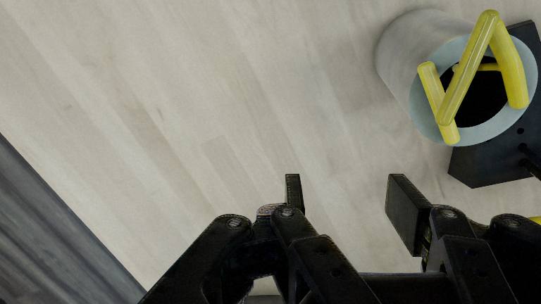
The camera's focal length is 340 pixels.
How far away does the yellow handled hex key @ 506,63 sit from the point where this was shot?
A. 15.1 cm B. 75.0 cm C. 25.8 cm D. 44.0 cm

C

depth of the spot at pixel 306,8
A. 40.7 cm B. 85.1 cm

A

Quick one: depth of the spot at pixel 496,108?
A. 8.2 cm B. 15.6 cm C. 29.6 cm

C

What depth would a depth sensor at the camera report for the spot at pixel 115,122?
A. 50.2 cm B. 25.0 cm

A

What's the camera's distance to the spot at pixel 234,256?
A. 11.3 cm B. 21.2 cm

A

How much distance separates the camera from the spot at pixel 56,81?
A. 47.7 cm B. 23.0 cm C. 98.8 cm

A

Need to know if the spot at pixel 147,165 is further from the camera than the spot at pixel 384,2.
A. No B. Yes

B

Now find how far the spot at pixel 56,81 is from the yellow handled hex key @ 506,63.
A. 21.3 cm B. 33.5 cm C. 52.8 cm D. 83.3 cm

C

